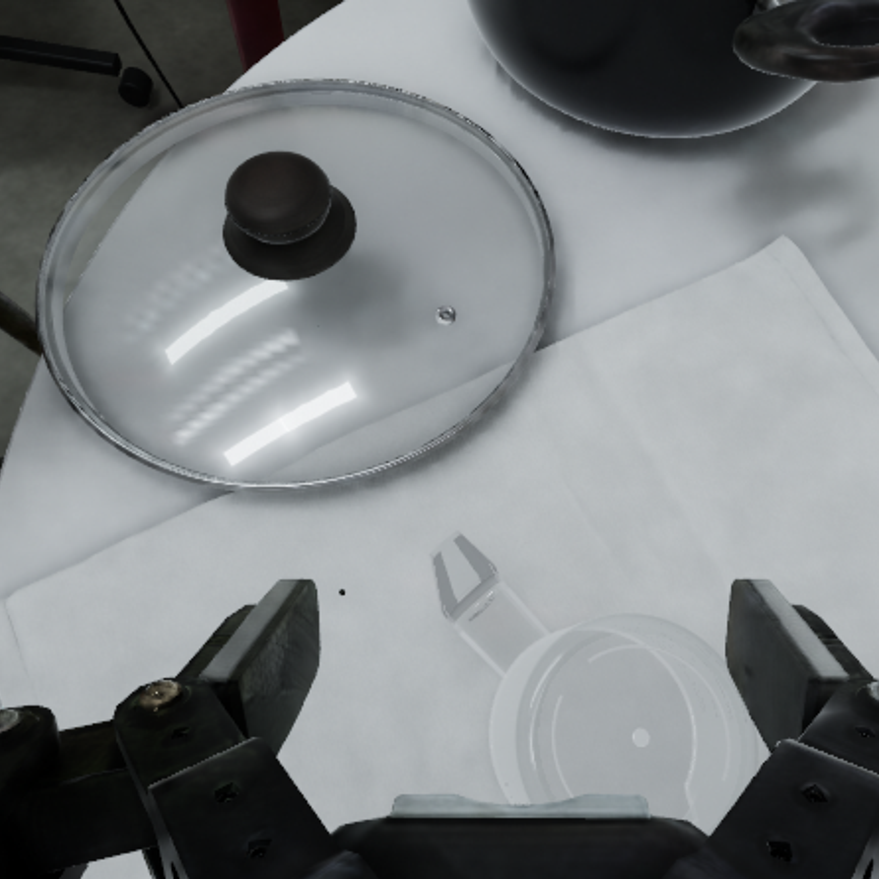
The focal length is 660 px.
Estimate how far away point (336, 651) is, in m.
0.265
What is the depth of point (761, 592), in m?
0.125
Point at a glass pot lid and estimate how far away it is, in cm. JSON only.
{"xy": [227, 219], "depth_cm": 30.3}
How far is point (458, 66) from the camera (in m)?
0.397
